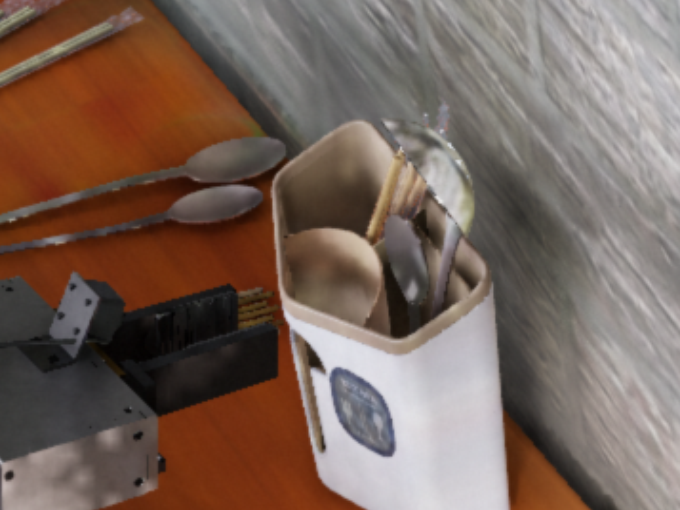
<question>What's the range from the camera to the long steel spoon at column 248, row 153? Answer in a sentence.</question>
<answer>It's about 2.75 metres away.</answer>
<question>Find the distance between the surface at column 330, row 436 and the camera. Tell me briefly.</question>
<answer>Somewhere near 2.47 metres.</answer>
<question>Work out how far the surface at column 218, row 198 is from the camera's viewpoint. Tell me briefly.</question>
<answer>Close to 2.72 metres.</answer>
<question>Is the surface at column 103, row 242 or is the silver perforated steel ladle at column 414, row 136 the farther one from the camera? Answer in a sentence.</question>
<answer>The surface at column 103, row 242 is further away.</answer>
<question>Does the surface at column 420, row 44 sit beyond the 1 metre mark from the camera? Return a boolean.</question>
<answer>true</answer>
